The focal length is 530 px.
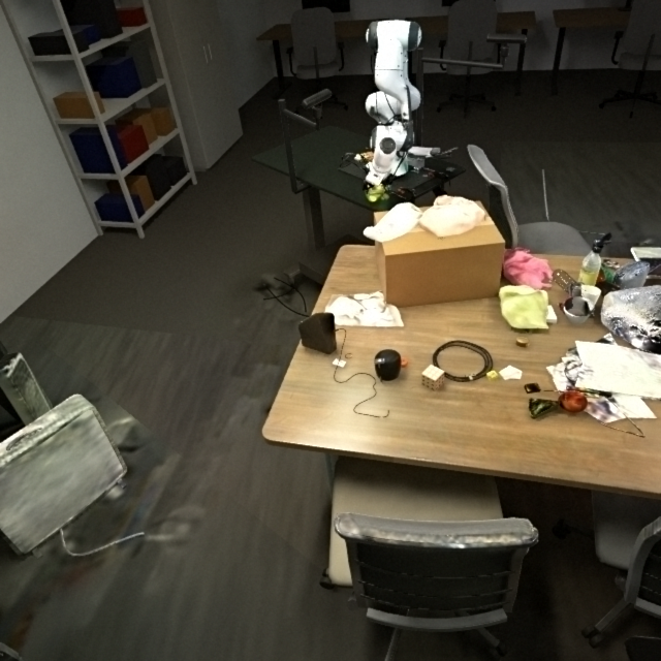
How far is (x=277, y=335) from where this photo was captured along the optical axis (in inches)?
128.53

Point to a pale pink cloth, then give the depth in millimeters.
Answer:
(462, 213), 2128 millimeters

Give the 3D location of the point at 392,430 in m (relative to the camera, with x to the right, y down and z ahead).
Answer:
(0.202, 0.323, 1.720)

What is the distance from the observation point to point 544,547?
210.9cm

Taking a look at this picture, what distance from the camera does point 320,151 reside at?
120.29 inches

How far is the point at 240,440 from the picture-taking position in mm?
2664

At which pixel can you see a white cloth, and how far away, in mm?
(377,315), 2144 mm

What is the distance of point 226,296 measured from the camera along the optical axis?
3624 mm

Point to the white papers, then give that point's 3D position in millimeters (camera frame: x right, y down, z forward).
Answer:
(625,403), at (949, 234, 1711)

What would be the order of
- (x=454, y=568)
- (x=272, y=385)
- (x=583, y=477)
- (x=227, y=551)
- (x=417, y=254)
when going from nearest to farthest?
(x=454, y=568) < (x=583, y=477) < (x=417, y=254) < (x=227, y=551) < (x=272, y=385)

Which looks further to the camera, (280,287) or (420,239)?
(280,287)

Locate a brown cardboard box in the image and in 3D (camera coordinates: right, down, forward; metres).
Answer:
[452,271], at (0.483, -0.234, 2.097)

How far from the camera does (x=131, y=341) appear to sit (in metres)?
3.350

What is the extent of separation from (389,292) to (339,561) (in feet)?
3.360

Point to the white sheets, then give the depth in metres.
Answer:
[643, 371], 1.795 metres

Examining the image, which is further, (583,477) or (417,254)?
(417,254)

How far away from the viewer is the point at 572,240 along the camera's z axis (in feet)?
9.105

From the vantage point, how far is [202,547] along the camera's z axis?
2.243m

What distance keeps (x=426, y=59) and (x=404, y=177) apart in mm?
608

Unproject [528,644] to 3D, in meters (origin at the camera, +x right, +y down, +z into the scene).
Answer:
(0.690, 1.097, 1.854)

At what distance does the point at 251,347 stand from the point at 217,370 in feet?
0.829

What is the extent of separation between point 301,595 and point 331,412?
2.614ft
